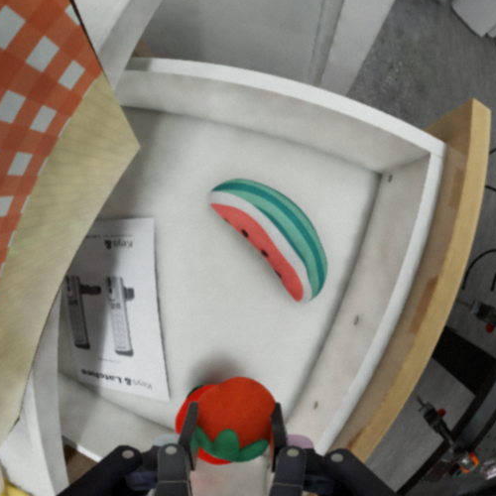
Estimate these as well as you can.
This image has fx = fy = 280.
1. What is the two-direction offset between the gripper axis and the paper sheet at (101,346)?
Left by 16.9cm, then down by 3.4cm
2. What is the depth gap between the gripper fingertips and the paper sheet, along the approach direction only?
14.6cm
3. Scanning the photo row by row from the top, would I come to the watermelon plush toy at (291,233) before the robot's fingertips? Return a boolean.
True
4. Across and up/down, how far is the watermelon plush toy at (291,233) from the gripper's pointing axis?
Right by 4.0cm, then up by 10.2cm
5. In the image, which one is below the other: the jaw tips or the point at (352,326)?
The jaw tips
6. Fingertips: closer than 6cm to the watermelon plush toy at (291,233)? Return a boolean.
False
